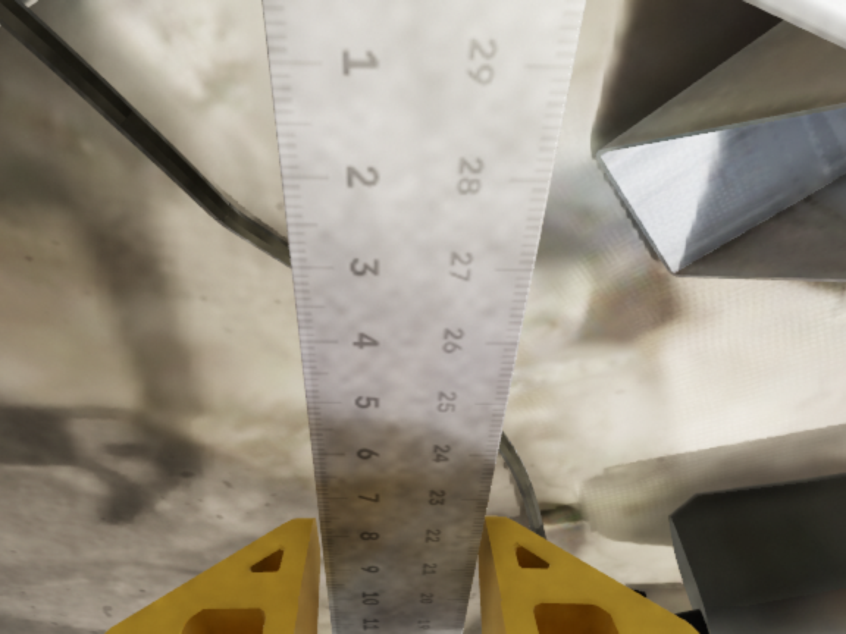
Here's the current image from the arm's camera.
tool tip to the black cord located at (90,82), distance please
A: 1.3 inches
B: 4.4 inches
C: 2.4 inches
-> B
